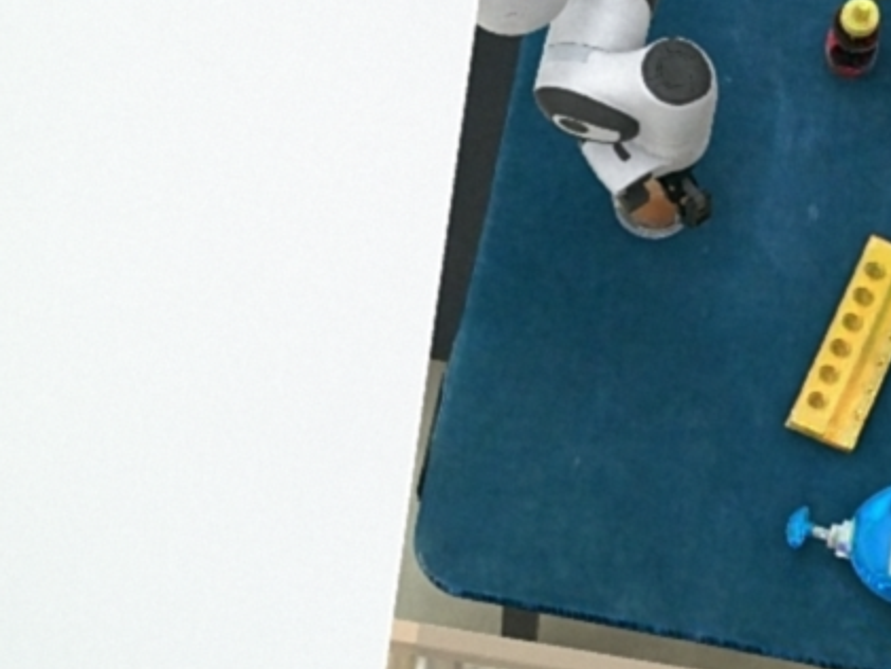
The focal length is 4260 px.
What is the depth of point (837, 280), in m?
4.543
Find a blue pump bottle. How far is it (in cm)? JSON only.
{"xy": [885, 538], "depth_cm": 439.3}
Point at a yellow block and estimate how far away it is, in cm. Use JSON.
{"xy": [864, 352], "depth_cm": 450.6}
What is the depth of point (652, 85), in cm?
416.7
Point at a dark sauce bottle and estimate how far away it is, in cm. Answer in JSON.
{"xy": [860, 62], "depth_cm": 456.5}
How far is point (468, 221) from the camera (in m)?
5.070
